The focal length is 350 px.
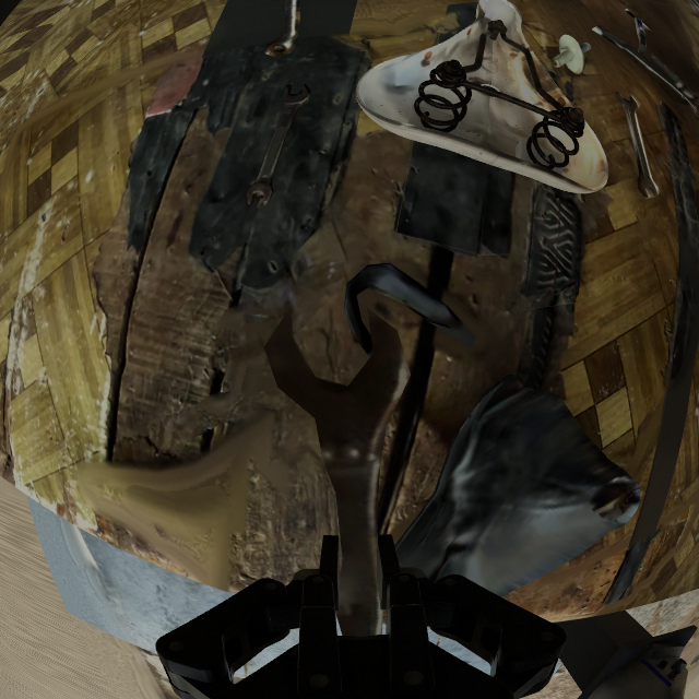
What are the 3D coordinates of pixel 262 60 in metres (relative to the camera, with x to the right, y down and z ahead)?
(-0.087, -0.288, 0.264)

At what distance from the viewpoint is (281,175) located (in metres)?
0.264

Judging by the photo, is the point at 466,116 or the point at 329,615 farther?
the point at 466,116

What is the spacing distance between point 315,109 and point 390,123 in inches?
3.34

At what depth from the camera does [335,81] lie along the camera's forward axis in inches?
10.39

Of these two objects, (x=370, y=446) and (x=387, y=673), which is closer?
(x=387, y=673)

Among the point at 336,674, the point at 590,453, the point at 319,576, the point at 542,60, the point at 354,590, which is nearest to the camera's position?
the point at 336,674

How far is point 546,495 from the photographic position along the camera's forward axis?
25.8 cm

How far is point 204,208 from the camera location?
0.264 meters

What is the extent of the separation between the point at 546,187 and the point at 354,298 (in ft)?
0.670

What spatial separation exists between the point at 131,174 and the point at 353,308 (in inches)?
9.86

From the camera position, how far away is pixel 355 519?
15.9 centimetres

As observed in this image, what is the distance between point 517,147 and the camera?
0.828 ft

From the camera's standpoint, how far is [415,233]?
0.261 m

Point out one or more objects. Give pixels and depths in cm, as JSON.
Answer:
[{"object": "black tyre tread strip", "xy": [547, 250], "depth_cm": 26.2}, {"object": "white bicycle seat", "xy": [537, 147], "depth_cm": 22.1}, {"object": "dark grey seat cover", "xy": [495, 471], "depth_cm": 25.8}]

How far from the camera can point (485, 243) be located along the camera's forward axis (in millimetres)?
261

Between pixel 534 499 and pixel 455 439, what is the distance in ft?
0.356

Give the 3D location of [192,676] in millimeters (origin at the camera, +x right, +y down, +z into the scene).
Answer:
(-47, 98, 67)
